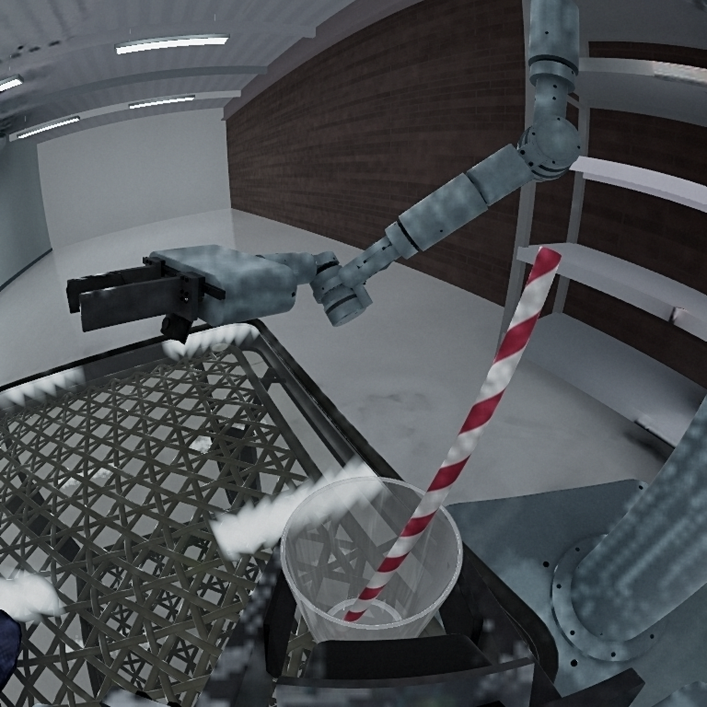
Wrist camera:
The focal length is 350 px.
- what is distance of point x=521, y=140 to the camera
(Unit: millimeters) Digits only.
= 364
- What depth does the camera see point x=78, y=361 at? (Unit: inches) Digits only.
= 17.9
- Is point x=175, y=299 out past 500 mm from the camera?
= No.
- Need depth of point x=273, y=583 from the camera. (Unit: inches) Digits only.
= 3.8
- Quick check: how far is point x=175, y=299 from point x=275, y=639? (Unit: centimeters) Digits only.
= 26.4
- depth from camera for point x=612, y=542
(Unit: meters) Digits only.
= 0.341
